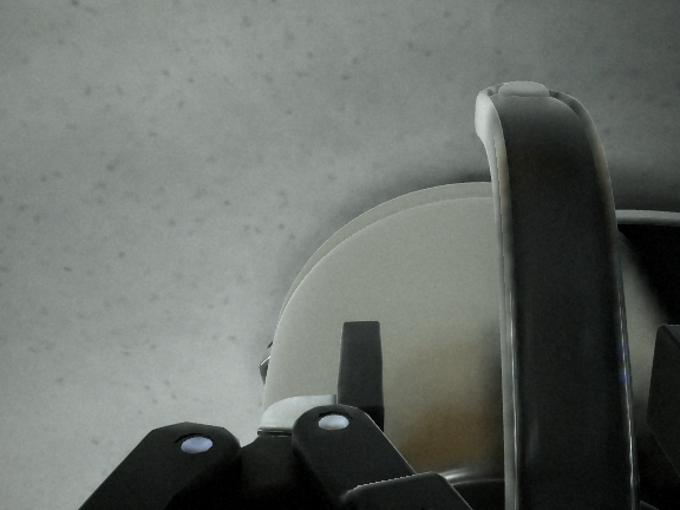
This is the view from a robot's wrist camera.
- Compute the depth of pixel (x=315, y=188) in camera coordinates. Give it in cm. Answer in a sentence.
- Pixel (x=315, y=188) appears at a camera distance of 31.9 centimeters.
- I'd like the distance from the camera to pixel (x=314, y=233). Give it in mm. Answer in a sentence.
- From the viewpoint of this photo, pixel (x=314, y=233) is 328 millimeters away.
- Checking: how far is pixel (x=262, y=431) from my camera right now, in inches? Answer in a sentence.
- The depth of pixel (x=262, y=431) is 5.1 inches.
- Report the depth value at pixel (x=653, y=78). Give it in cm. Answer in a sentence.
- From the viewpoint of this photo, pixel (x=653, y=78) is 29.3 centimeters away.
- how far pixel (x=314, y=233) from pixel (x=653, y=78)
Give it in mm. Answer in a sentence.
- A straight line from pixel (x=314, y=233) to pixel (x=653, y=78) would be 132 millimeters long.
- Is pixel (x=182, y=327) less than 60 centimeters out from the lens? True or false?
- True.
